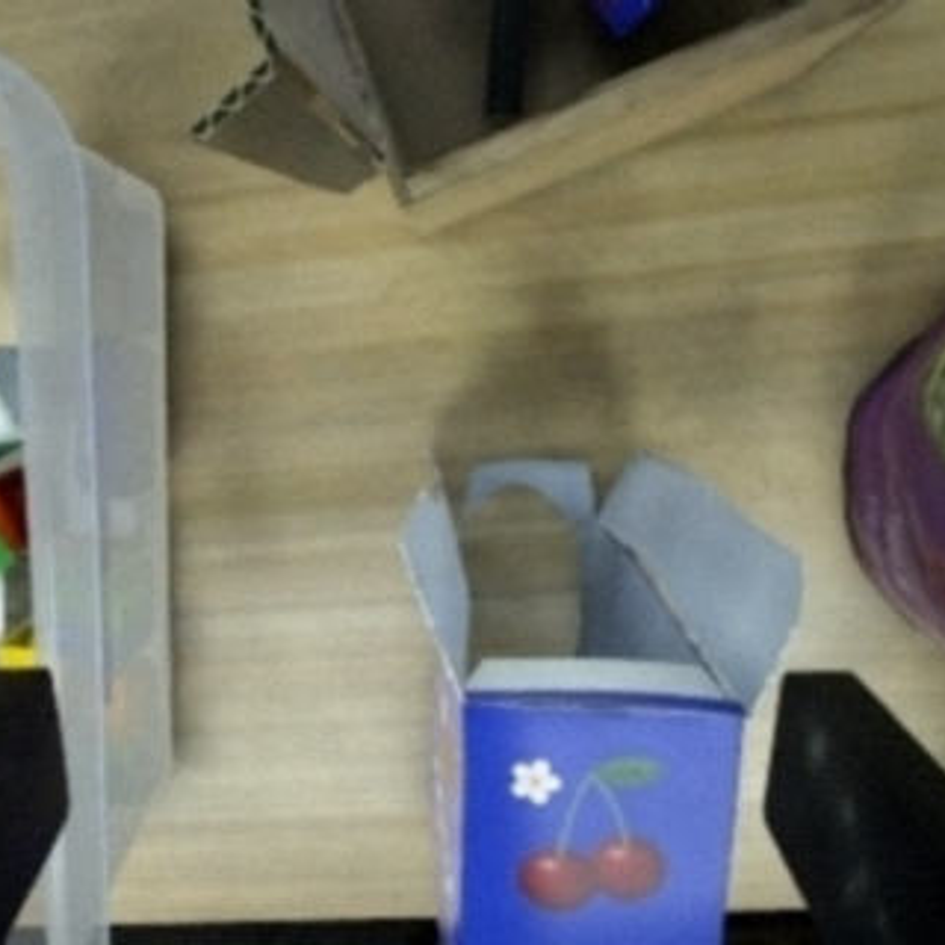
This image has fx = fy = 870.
### At what distance from the camera does the black marker at x=506, y=63 appear, in millimeters? Tell me briefly.
It's about 326 mm away.

### Would the tool's pointing direction hit within 50 mm of the point at x=231, y=276? Return a boolean.
False

### For the next grasp on the blue box at x=621, y=798, shift left or shift right? Tell me briefly.
Easy: right.

### What's the distance from my viewpoint to the blue box at x=621, y=798, in millimeters? Tell me briefly.
I'd estimate 217 mm.

